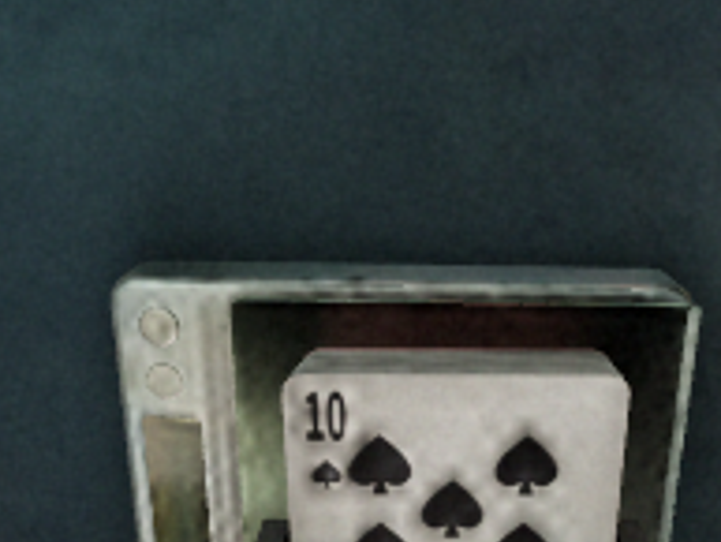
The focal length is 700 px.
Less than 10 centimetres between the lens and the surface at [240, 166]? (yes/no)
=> no
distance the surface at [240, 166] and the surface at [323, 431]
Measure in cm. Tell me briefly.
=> Estimated: 6.8 centimetres.
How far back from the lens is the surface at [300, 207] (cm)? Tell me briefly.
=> It's 16.1 centimetres away.
